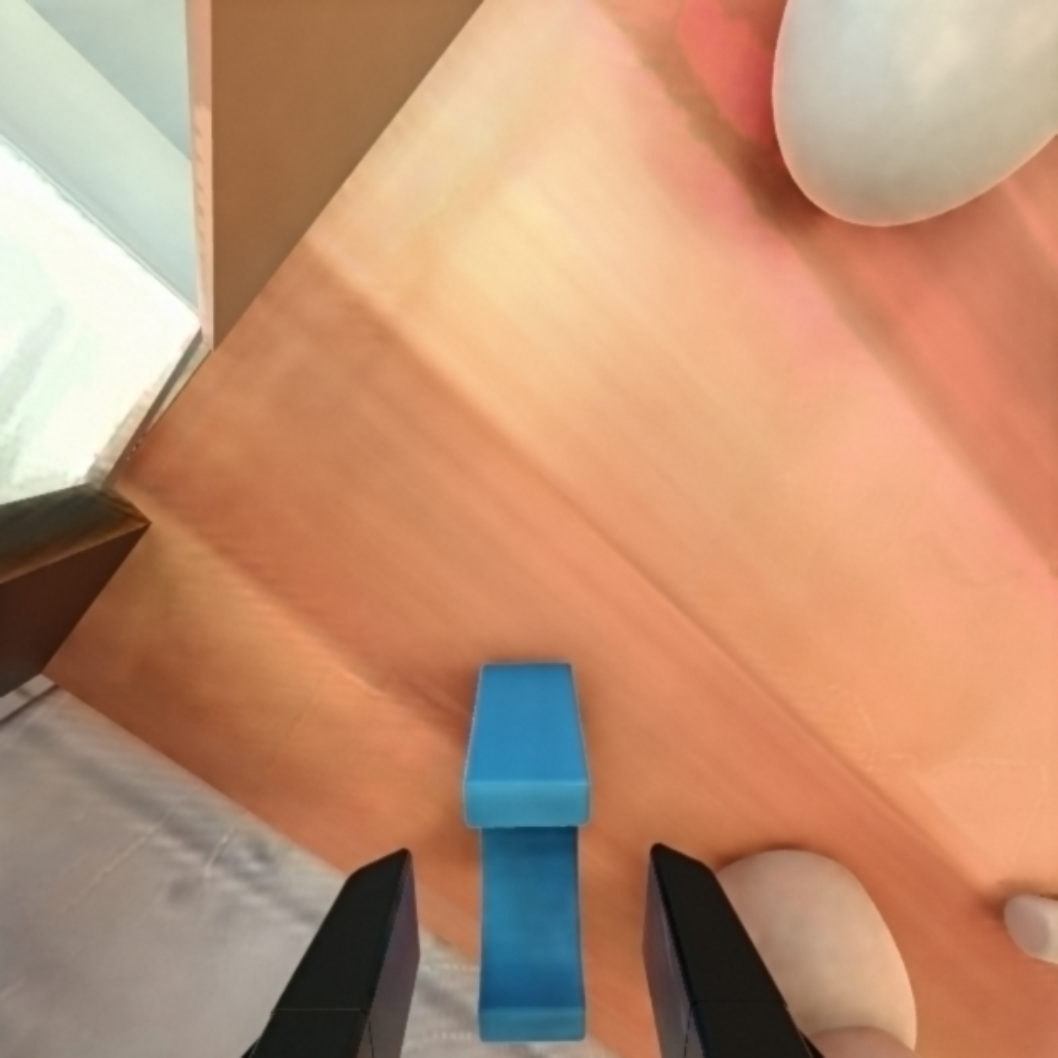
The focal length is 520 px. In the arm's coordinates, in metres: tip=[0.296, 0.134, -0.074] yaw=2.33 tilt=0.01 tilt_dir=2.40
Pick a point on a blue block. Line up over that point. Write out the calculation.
Blue block: pixel (533, 941)
Spot straight below the gripper: (525, 846)
Gap right in the picture ≈ 0.002 m
Gap up in the picture ≈ -0.016 m
Picture right, in the arm's axes = (cos(yaw), sin(yaw)) = (cos(2.33), sin(2.33)) = (-0.688, 0.725)
Picture up, in the arm's axes = (-sin(yaw), cos(yaw)) = (-0.725, -0.688)
Move = gap right × picture right + gap up × picture up = 0.002 × (-0.688, 0.725) + (-0.016) × (-0.725, -0.688) = (0.010, 0.012) m
Target = tip + move = (0.296, 0.134) + (0.010, 0.012) = (0.306, 0.146) m
Length of the move = √(0.010² + 0.012²) = 0.016 m
Already lined up (within 0.02 m)? 0.016 < 0.02, so yes
